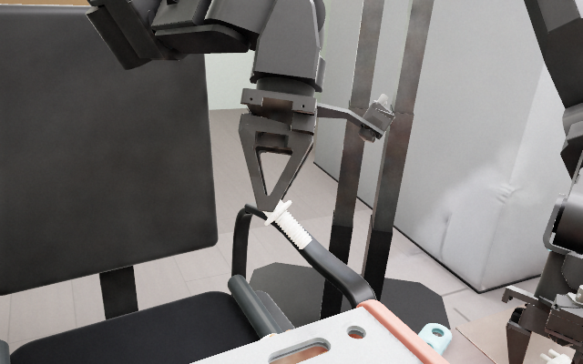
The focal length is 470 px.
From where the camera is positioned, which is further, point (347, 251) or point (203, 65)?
point (347, 251)

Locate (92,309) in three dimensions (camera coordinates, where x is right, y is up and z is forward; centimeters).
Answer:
(-69.9, -45.0, 164.4)

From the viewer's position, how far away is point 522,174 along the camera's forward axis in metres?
1.74

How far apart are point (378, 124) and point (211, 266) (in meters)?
1.62

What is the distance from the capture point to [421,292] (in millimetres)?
1486

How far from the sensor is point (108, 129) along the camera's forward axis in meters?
0.90

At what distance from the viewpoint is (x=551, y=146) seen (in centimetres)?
175.1

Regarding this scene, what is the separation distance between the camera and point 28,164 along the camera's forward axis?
841 millimetres

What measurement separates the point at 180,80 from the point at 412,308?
95.1 centimetres

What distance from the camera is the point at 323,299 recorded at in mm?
1200

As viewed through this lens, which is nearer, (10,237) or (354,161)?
(10,237)

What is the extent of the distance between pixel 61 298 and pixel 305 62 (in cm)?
161.2

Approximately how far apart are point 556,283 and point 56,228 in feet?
2.72

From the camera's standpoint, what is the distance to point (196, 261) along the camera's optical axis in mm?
1968

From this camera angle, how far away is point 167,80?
0.93 metres

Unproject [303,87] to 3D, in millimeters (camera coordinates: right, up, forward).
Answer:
(11, 86, 428)

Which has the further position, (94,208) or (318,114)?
(94,208)

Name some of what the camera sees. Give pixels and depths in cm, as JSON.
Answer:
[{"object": "white hex head bolt", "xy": [278, 212], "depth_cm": 42.4}]
